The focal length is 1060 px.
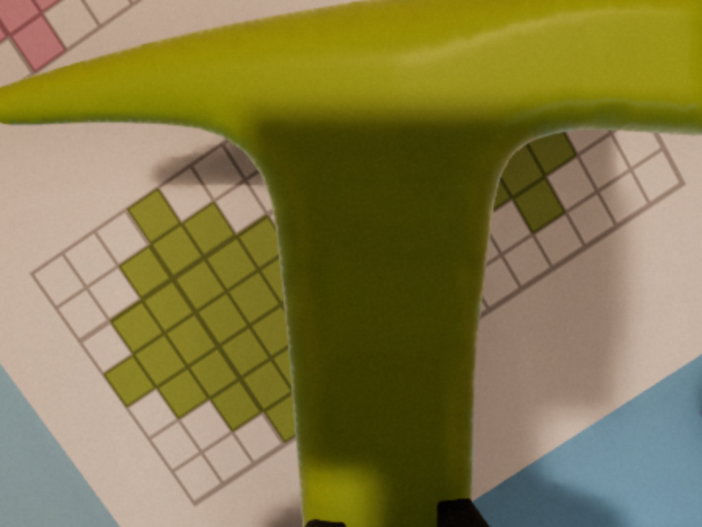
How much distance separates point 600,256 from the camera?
0.166 m

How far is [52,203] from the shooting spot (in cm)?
16.6

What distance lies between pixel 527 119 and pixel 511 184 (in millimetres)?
70

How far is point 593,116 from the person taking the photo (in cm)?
9.5

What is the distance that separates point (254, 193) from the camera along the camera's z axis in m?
0.166

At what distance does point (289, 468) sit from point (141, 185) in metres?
0.051

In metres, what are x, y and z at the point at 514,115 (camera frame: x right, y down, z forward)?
(0.015, -0.013, 0.095)

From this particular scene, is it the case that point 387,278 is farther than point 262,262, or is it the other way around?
point 262,262

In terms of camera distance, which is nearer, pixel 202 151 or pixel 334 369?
pixel 334 369

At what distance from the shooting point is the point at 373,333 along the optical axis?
10.2cm

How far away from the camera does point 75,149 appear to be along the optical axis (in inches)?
6.50

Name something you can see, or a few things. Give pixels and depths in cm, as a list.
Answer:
- yellow green hammer (337,98): 9.6 cm

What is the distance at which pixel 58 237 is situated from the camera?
16.7cm

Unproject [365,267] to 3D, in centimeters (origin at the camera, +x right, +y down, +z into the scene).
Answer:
(0.1, 0.0, 10.1)

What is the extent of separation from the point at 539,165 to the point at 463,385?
6.9 centimetres

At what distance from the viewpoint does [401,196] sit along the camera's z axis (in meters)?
0.098
